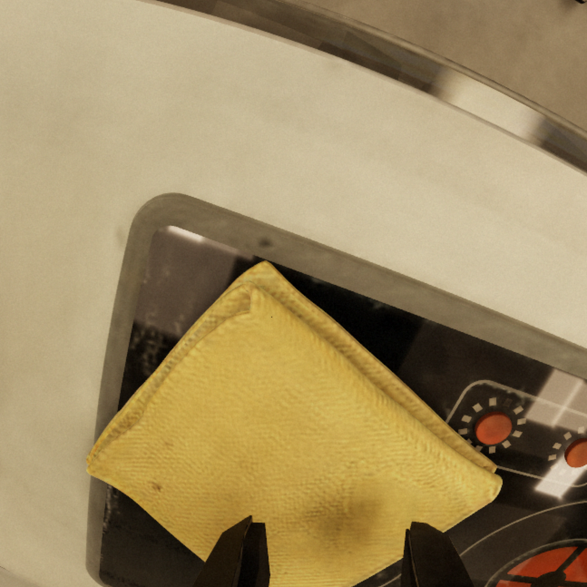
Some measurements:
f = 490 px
[request] How long is a straight line from the fingertips to the yellow towel @ (367, 469), in millimeters?
[reply] 26
[request] How long is a straight line from the fingertips to point (176, 301), in millimeters?
[reply] 82
[request] How long is a straight line from the fingertips to point (317, 517), in millimeters?
[reply] 21
